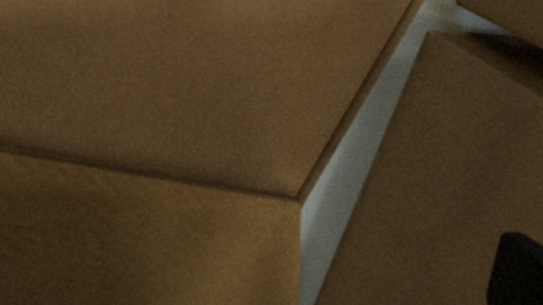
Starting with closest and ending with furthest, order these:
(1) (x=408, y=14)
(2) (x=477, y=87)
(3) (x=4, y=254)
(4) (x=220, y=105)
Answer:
(3) (x=4, y=254), (4) (x=220, y=105), (1) (x=408, y=14), (2) (x=477, y=87)

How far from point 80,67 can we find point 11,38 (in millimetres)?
22

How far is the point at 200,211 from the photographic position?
25.3 cm

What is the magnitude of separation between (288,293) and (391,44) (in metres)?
0.101

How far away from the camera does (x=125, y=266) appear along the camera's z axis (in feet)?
0.749

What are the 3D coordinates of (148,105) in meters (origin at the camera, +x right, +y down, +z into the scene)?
(-0.037, -0.014, 0.225)

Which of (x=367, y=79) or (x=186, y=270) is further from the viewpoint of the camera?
(x=367, y=79)

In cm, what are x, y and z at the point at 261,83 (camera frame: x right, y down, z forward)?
(-0.3, -2.3, 24.9)

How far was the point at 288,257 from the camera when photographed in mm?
284

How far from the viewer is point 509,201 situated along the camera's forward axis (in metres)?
0.468

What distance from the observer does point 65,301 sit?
212 millimetres

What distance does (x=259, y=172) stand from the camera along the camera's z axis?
273mm

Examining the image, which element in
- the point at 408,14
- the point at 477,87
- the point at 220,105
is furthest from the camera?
the point at 477,87

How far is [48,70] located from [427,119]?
14.26 inches

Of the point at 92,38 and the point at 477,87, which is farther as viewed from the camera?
the point at 477,87

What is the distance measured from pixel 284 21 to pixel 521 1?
28.4 centimetres

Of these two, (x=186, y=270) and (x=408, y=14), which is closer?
(x=186, y=270)

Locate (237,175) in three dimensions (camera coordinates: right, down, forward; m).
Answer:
(-0.012, 0.008, 0.267)

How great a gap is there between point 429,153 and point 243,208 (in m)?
0.278

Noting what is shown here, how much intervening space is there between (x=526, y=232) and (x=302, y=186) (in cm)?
22.3

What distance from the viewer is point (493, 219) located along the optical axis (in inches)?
18.82

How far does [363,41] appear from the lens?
26.8 cm

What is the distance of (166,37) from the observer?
8.48 inches
